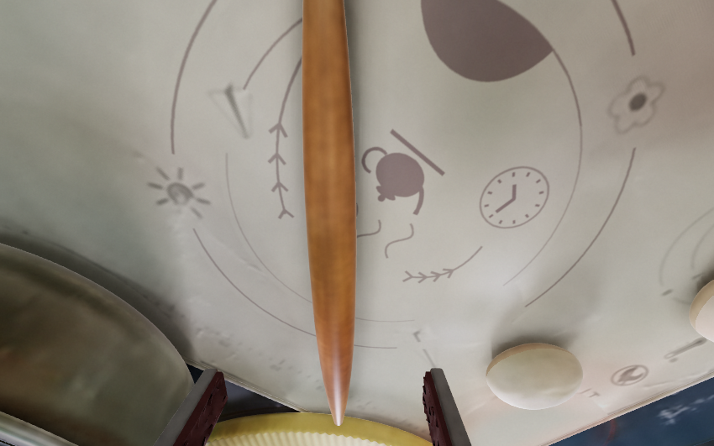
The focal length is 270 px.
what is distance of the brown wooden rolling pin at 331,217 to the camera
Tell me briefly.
Close to 5 inches.
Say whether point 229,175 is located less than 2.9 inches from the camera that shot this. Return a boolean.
false
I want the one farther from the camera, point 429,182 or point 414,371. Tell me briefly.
The more distant is point 414,371.
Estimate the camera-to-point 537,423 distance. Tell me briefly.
11 inches from the camera.
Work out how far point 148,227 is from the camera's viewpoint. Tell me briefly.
Looks like 7 inches.
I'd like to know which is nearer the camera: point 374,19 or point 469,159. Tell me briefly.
Going with point 374,19.
